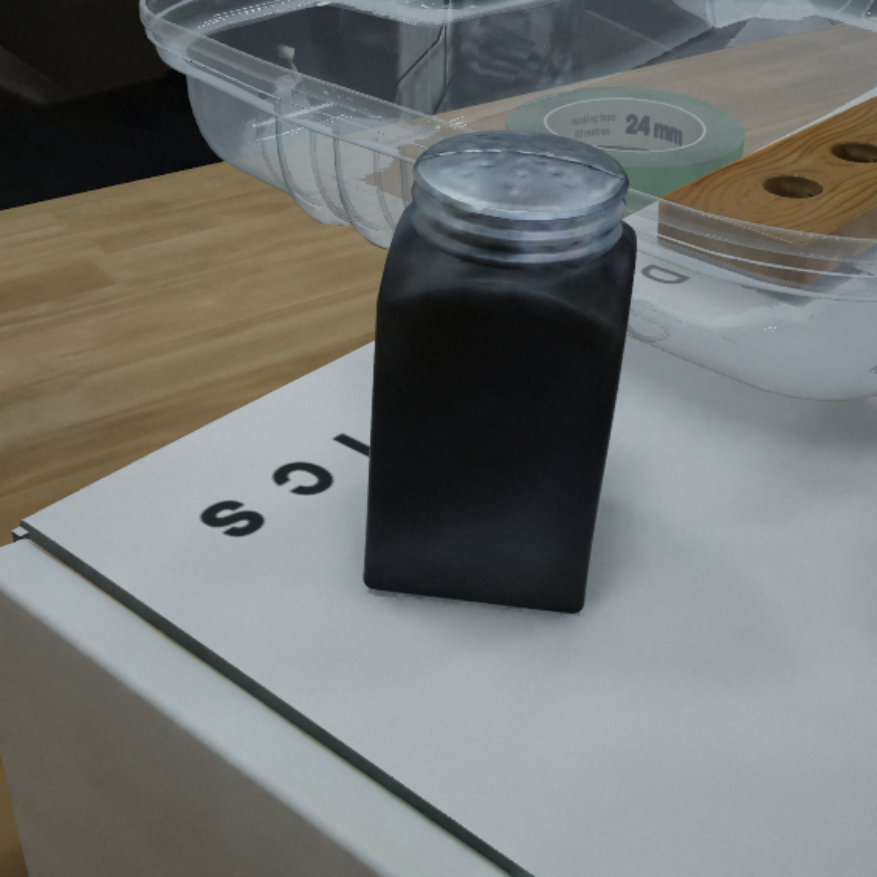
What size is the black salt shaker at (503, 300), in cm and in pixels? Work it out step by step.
Physical span ≈ 7.2 cm
Endpoints: (466, 600), (525, 131)
Span in pixels = √((525 - 466)² + (600 - 131)²) = 473 px
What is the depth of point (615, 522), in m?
0.24
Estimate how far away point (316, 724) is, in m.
0.20
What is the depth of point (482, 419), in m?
0.20
